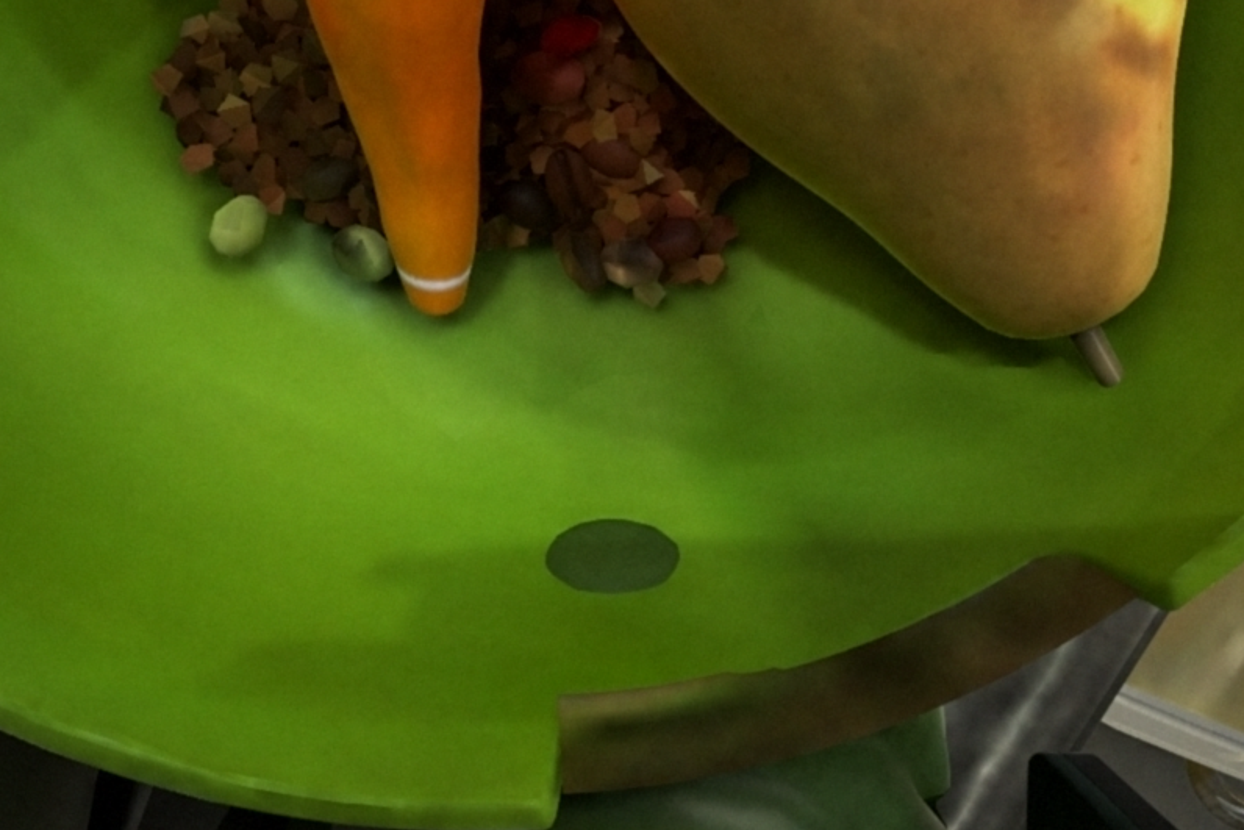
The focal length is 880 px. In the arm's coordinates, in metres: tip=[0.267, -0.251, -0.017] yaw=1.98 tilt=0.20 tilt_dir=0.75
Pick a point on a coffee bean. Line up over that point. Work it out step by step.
Coffee bean: pixel (529, 210)
Going straight down, the gripper lands at: (617, 564)
Gap right in the picture ≈ -0.017 m
Gap up in the picture ≈ 0.071 m
Picture right, in the arm's axes = (cos(yaw), sin(yaw)) = (cos(1.98), sin(1.98)) = (-0.398, 0.917)
Picture up, in the arm's axes = (-sin(yaw), cos(yaw)) = (-0.917, -0.398)
Move = gap right · picture right + gap up · picture up = -0.017 · (-0.398, 0.917) + 0.071 · (-0.917, -0.398) = (-0.058, -0.044) m
Goal = tip + move = (0.267, -0.251) + (-0.058, -0.044) = (0.209, -0.295) m
Length of the move = √((-0.058)² + (-0.044)²) = 0.073 m
Lined up to begin with (within 0.02 m)? 0.073 ≥ 0.02, so no
